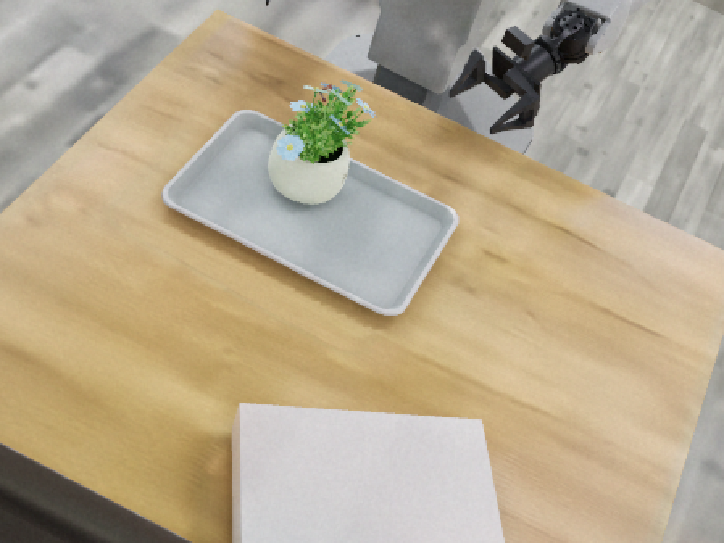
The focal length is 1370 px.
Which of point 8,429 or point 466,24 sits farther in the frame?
point 466,24

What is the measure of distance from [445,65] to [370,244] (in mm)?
657

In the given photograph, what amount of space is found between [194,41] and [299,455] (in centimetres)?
88.2

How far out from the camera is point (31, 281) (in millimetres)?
1847

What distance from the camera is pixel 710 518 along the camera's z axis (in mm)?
2849

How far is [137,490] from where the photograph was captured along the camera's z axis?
165.9 cm

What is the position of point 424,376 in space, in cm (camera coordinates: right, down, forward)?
(8.7, 14.5, 189.3)

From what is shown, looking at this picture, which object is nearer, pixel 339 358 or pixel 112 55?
pixel 339 358

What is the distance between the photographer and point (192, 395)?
1.777 meters

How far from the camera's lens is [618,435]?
1901 mm

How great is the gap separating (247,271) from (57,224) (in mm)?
267

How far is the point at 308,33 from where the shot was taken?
145.48 inches

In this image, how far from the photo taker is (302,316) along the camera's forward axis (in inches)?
75.48

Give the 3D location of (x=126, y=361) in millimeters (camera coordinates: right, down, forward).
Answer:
(-302, 116, 1791)

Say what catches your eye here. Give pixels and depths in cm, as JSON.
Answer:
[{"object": "pale flat box", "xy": [344, 493], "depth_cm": 165.1}, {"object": "potted plant", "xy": [303, 155], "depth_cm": 200.4}, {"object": "grey tray", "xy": [384, 265], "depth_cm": 202.2}]

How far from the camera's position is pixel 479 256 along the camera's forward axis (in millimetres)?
2089

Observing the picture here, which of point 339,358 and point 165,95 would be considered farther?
point 165,95

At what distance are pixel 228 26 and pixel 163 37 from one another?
4.057 feet
